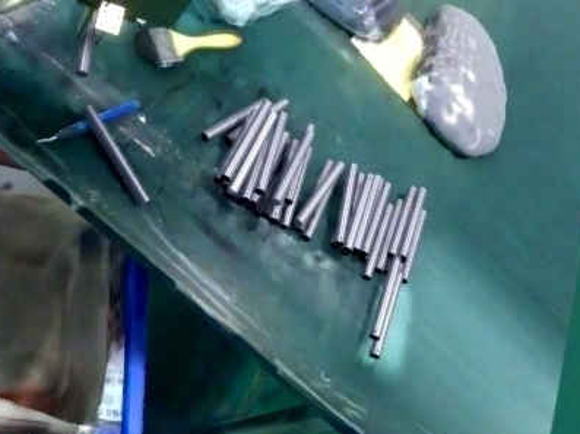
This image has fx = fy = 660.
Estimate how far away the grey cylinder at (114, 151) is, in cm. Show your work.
Physical span ≈ 14.1 cm
Opposite edges: (86, 106), (146, 203)
Span in pixels = √((146 - 86)² + (203 - 106)²) = 114 px
Distance = focal length × physical span / span in pixels = 660 × 14.1 / 114 = 81.6 cm
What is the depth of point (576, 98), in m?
1.616
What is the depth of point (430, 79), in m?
1.242
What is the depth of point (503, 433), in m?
1.011
